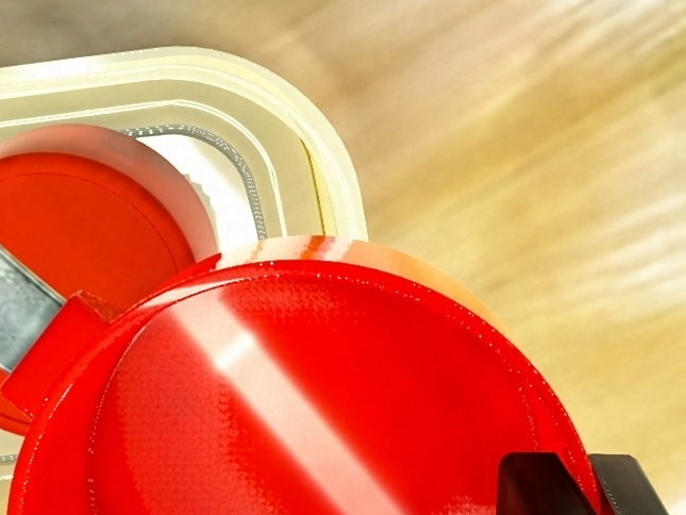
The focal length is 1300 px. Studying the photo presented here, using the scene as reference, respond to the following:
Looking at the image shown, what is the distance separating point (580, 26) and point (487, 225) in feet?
0.15

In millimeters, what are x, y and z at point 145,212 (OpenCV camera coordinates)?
(-38, -9, 249)

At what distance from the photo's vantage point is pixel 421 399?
0.19 m

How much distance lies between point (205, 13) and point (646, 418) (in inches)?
5.37

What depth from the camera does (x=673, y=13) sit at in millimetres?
282

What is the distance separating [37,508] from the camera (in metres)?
0.16

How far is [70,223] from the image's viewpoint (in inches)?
9.83

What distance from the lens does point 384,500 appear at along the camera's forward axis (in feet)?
0.62

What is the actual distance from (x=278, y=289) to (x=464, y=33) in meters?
0.12

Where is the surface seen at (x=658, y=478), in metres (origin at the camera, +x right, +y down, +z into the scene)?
(0.075, 0.052, 0.308)

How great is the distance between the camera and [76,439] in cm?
17.9

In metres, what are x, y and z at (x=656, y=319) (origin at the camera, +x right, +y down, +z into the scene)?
(0.071, 0.014, 0.299)

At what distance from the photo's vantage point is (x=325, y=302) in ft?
0.60

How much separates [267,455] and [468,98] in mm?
122

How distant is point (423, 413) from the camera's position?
0.19 meters

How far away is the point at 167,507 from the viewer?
0.619 feet

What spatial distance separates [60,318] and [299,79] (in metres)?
0.14

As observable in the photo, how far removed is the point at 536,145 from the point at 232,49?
69mm
